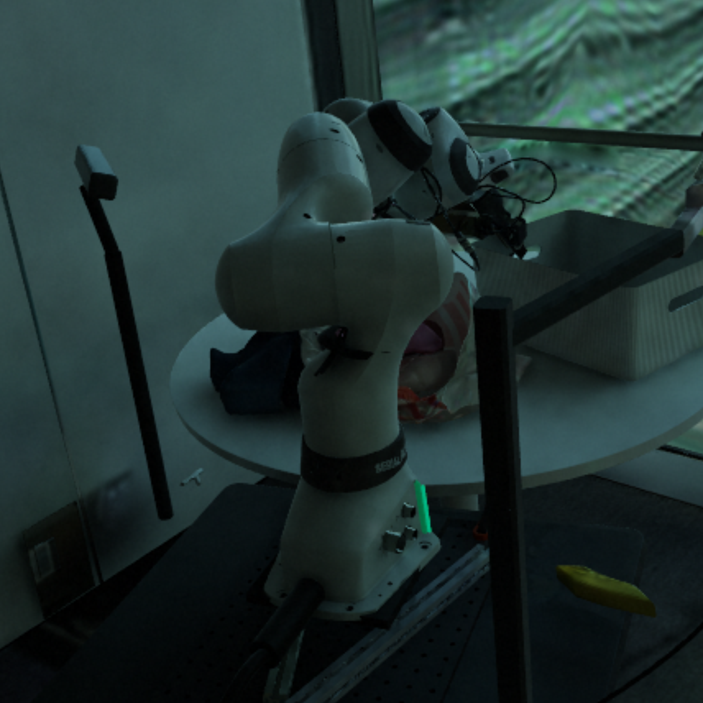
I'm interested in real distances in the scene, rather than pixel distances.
pixel <355, 55> to pixel <334, 436> straight line: 2.1 m
pixel <457, 278> to pixel <404, 697> straight line: 0.8 m
pixel <521, 294> to pixel <546, 261> straight line: 0.2 m
pixel <355, 55> z distance from camera: 3.0 m
pixel <521, 294> distance to camera: 1.8 m
nearer item, pixel <457, 278> vs pixel <546, 261>: pixel <457, 278>
d_depth(pixel <404, 697>, pixel <531, 319>): 0.3 m
